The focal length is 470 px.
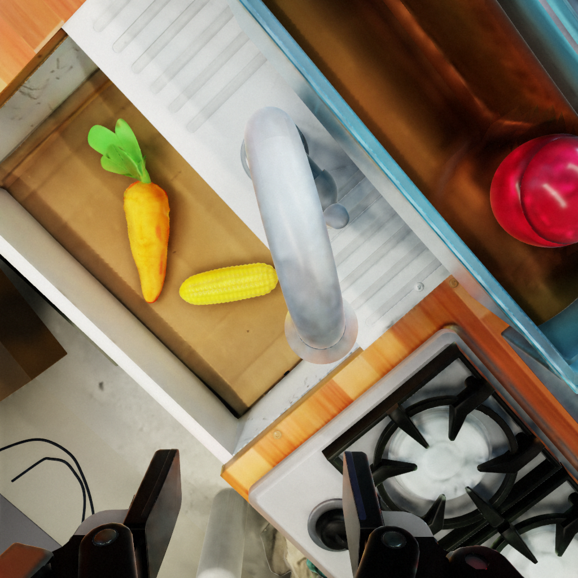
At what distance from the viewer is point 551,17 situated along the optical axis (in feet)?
0.62

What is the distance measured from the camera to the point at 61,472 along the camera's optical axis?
100.8 cm

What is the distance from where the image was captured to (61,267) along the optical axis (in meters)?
0.41

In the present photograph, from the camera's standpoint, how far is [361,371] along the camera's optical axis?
0.39 metres

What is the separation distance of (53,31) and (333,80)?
23.4 centimetres

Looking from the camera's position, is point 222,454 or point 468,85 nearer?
point 468,85

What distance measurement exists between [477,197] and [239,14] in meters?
0.15

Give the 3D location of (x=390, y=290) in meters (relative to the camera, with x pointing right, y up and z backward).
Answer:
(0.080, -0.002, -0.372)

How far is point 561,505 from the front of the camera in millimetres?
397

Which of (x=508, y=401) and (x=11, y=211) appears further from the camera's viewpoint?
(x=11, y=211)

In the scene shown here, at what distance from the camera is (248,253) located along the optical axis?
45.7cm

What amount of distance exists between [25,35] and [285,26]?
227 mm

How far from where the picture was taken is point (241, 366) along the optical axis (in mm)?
472

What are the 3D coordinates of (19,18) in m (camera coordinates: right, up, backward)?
(-0.187, 0.187, -0.327)

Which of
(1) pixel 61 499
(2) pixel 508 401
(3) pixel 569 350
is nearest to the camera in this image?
(3) pixel 569 350

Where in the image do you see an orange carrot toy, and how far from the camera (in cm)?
(144,239), 41.4 cm

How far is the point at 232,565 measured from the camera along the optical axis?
825 mm

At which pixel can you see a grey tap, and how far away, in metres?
(296, 215), 0.144 metres

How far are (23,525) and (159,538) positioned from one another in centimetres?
113.5

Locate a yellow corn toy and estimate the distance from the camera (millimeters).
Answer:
(211, 287), 428 millimeters
